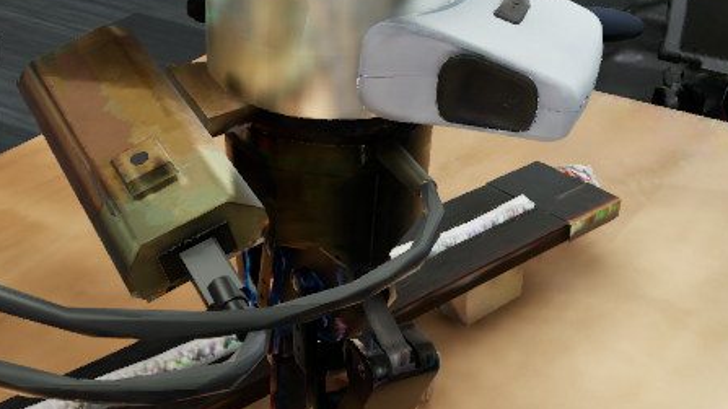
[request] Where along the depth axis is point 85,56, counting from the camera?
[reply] Roughly 37.5cm.
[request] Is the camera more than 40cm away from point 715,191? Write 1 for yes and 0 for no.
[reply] 1
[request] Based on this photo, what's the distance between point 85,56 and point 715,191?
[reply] Roughly 57.5cm.
